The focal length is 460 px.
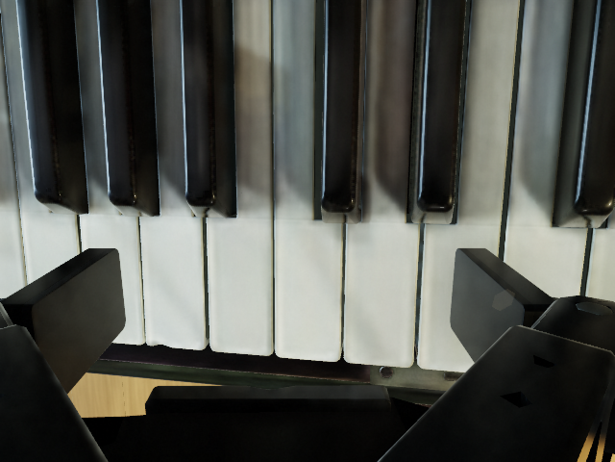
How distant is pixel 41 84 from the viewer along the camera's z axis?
143 millimetres

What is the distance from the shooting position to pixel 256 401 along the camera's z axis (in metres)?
0.053

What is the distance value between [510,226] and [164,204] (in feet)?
0.363

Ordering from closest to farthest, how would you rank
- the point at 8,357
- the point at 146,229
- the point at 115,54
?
the point at 8,357, the point at 115,54, the point at 146,229

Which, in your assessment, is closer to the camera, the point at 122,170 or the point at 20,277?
the point at 122,170

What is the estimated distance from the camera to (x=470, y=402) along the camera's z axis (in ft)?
0.137

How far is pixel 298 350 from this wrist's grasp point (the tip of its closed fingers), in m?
0.038

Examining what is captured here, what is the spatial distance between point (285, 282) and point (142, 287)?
52mm

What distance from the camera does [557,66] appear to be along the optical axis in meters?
0.128

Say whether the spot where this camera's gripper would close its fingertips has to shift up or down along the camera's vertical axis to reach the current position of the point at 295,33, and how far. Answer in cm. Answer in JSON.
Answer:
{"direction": "up", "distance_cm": 7.1}

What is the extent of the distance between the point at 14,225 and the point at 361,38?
0.451 ft

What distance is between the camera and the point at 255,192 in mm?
149

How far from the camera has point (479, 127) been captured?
134mm

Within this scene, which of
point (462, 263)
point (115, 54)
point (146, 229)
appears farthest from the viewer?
point (146, 229)

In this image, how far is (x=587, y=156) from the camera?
120 millimetres

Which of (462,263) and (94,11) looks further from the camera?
(94,11)

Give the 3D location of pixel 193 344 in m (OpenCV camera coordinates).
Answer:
(-0.040, 0.040, 0.162)

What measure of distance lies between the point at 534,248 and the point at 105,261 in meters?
0.119

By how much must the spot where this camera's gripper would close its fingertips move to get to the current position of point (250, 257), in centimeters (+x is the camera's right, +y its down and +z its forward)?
(-1.4, -0.2, 2.2)

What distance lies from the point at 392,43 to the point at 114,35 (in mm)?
82

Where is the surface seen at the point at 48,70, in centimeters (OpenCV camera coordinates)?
(-8.1, -5.0, 14.3)

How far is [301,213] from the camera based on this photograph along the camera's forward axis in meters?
0.147

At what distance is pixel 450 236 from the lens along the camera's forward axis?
5.52 inches

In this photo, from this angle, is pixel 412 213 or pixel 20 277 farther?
pixel 20 277

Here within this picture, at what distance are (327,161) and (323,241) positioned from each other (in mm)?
28

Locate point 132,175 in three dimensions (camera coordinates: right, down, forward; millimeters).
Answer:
(-55, -17, 144)

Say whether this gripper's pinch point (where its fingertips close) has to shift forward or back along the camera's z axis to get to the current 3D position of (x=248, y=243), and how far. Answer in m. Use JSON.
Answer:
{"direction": "forward", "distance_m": 0.021}
